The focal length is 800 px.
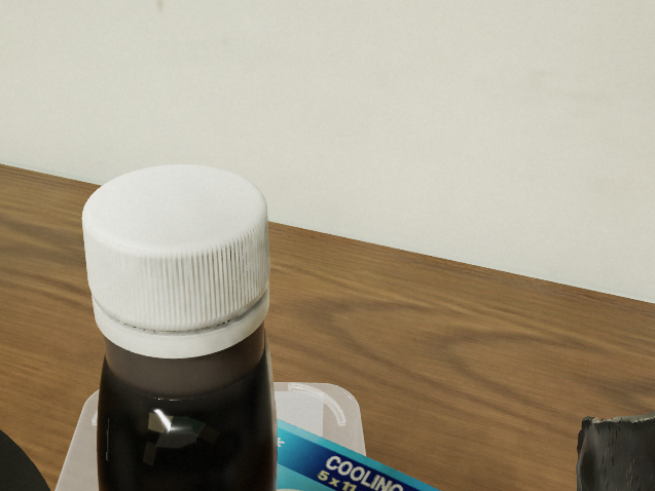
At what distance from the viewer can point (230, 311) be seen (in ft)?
0.406

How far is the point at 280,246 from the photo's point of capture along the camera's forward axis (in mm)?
620

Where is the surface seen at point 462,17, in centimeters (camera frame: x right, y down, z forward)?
(8.7, -14.8, 51.8)

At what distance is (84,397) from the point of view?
0.470 meters

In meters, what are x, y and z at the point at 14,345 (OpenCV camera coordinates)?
(-0.200, 0.064, 0.507)

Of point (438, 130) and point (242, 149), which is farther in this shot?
point (242, 149)

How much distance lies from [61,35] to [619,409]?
0.492 metres

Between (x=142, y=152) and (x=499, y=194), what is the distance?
294mm

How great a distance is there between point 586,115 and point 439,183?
0.369 feet

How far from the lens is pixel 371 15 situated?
53.7cm

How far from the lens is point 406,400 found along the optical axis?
18.81 inches

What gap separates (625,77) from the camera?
50.2cm

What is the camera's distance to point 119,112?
2.131ft

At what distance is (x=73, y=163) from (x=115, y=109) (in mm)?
78

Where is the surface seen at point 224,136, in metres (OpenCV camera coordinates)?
(-0.081, -0.086, 0.626)

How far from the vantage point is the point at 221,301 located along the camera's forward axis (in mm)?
122

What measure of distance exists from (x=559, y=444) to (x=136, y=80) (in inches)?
16.18

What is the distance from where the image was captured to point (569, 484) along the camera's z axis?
1.403 feet

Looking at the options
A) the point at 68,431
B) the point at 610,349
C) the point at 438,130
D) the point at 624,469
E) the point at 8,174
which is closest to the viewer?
the point at 624,469

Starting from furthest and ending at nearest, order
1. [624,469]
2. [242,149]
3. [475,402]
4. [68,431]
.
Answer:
1. [242,149]
2. [475,402]
3. [68,431]
4. [624,469]

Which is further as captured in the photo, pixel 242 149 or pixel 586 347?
pixel 242 149

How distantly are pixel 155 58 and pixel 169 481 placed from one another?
52.9cm
